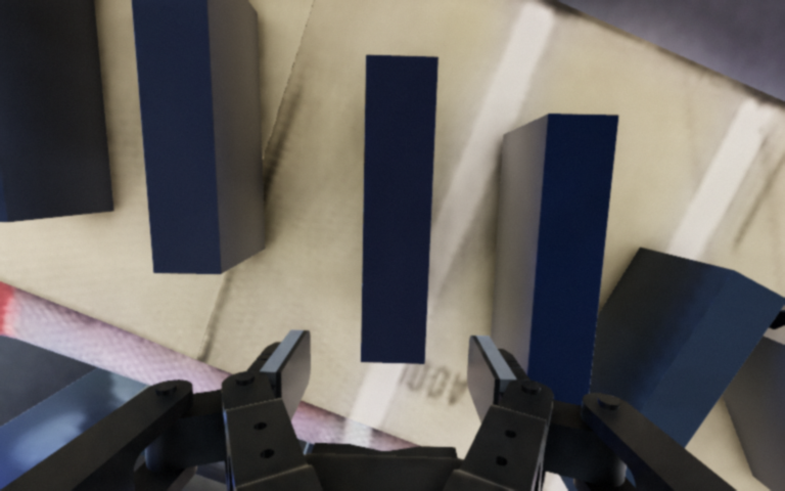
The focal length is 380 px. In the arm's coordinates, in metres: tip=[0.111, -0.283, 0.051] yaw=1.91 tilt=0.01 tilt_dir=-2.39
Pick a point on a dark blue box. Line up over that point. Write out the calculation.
Dark blue box: at (401, 310)
Where the gripper would land: (391, 314)
Error right in the image ≈ 0.005 m
Error up in the image ≈ 0.003 m
Image right, in the arm's axes = (cos(yaw), sin(yaw)) = (cos(1.91), sin(1.91)) = (-0.333, 0.943)
Image up, in the arm's axes = (-sin(yaw), cos(yaw)) = (-0.943, -0.333)
Move = error right × image right + error up × image up = 0.005 × (-0.333, 0.943) + 0.003 × (-0.943, -0.333) = (-0.004, 0.004) m
New position = tip + move = (0.111, -0.283) + (-0.004, 0.004) = (0.107, -0.279) m
Length of the move = √((-0.004)² + 0.004²) = 0.006 m
Lined up before the move (within 0.02 m)? 0.006 < 0.02, so yes
